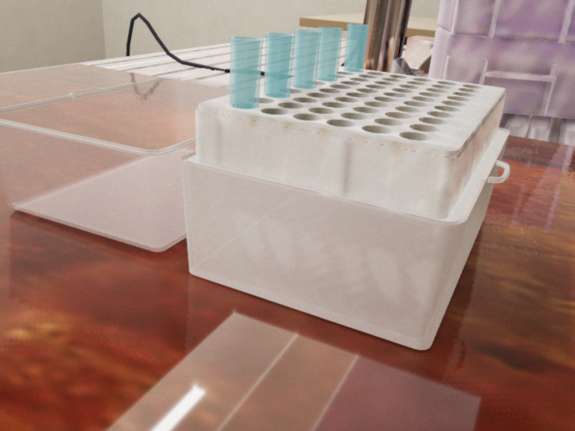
What's the depth to the spot at (528, 176)?
302 mm
Report the depth value at the white pipette tip holder @ (378, 192).
141 mm
Depth to the spot at (487, 397), please.
135 mm
Which would the camera see as farther away: the spot at (439, 331) or the spot at (123, 367)?
the spot at (439, 331)
Which of these two is further from the camera: the spot at (121, 327), the spot at (469, 87)?
the spot at (469, 87)
